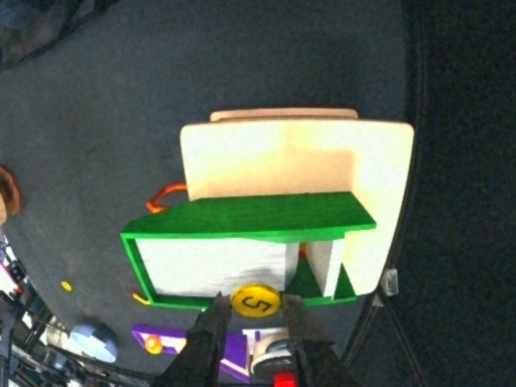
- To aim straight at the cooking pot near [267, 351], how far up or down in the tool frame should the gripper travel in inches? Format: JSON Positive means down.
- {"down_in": 11.1}
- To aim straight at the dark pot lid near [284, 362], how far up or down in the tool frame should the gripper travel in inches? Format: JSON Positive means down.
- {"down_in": 11.1}
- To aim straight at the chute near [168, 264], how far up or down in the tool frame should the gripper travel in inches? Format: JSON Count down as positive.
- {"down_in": -0.1}
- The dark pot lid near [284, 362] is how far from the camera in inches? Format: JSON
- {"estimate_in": 12.3}
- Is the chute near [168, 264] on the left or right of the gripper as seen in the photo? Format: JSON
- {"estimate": "left"}
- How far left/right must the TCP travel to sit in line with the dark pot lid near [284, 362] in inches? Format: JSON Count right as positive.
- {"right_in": 1.7}
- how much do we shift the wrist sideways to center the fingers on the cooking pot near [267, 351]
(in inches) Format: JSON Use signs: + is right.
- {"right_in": 0.7}
